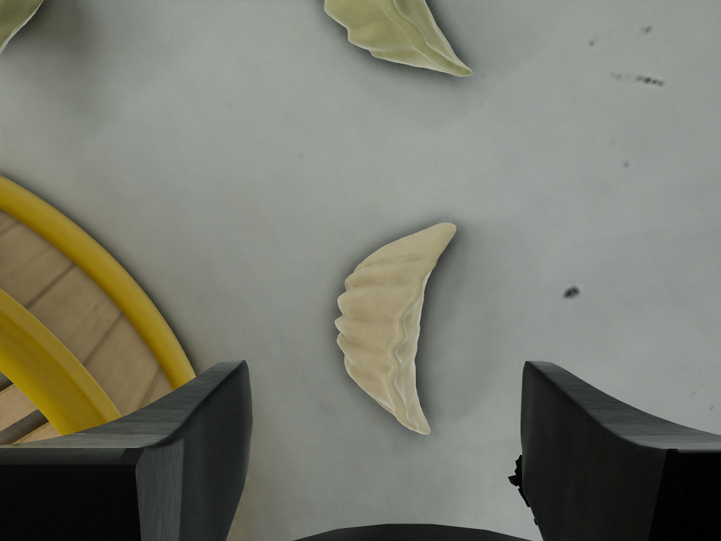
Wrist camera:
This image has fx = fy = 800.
The depth of the beige dumpling @ column 373, row 310 is 20.5 centimeters.
Out of the surface at column 241, row 40 and the surface at column 14, row 499, the one further from the camera is the surface at column 241, row 40.
The nearer to the camera, of the surface at column 226, row 473 and the surface at column 703, row 63, is the surface at column 226, row 473.
